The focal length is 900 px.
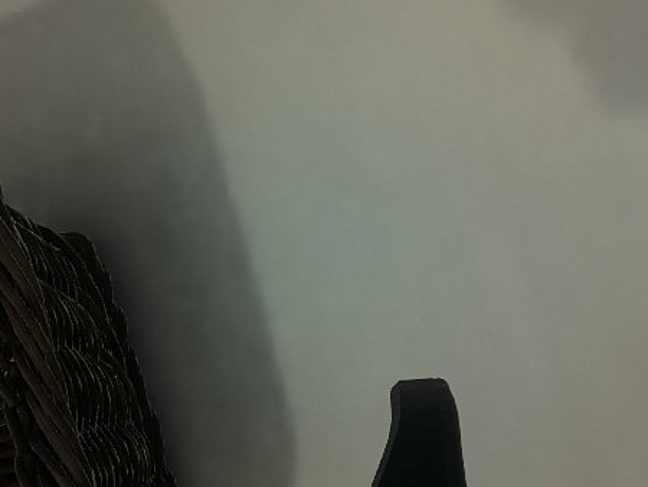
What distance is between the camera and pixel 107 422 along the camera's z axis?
0.27 meters

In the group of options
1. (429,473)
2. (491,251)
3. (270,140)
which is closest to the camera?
(429,473)

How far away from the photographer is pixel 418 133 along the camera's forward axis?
292 millimetres

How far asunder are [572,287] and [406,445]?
19.1 cm

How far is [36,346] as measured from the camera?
218 millimetres

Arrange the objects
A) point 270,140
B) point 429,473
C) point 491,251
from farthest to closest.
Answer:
point 270,140 > point 491,251 > point 429,473

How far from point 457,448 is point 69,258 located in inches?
8.83

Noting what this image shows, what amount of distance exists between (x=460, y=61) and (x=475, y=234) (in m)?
0.06

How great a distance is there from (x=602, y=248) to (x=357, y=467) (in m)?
0.10

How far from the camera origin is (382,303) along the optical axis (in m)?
0.29

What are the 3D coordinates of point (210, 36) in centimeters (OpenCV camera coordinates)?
(-3.9, -7.2, 31.5)

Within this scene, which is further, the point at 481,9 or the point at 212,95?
the point at 212,95

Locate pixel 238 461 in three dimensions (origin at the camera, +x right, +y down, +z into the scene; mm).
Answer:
(-29, 75, 304)

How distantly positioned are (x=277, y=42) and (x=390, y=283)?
91mm

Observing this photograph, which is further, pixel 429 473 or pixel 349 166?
pixel 349 166

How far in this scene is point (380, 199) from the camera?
11.58 inches

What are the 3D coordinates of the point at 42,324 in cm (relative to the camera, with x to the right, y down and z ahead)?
(-6.9, 2.0, 21.8)

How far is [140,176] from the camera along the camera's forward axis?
0.32m

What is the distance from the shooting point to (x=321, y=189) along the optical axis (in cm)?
30.0

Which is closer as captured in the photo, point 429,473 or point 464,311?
point 429,473

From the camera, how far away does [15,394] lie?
21.5 cm

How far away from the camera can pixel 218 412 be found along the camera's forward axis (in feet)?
1.01

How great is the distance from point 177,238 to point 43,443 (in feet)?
0.37
